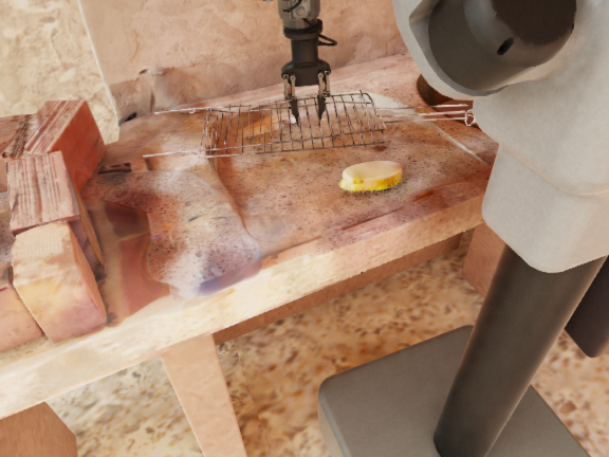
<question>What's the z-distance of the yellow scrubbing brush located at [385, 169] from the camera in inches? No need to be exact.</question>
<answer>33 in</answer>
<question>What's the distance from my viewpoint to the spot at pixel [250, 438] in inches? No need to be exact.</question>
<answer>57 in</answer>
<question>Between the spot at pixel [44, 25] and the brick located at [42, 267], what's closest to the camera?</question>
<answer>the brick located at [42, 267]</answer>
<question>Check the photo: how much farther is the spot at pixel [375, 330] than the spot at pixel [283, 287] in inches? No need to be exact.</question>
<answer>39 in</answer>
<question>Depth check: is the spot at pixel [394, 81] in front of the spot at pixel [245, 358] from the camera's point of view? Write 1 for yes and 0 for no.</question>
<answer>1</answer>
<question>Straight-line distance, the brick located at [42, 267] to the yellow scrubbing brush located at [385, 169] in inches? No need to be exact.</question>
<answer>22 in</answer>
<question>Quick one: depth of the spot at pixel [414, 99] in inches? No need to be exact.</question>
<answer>42 in</answer>
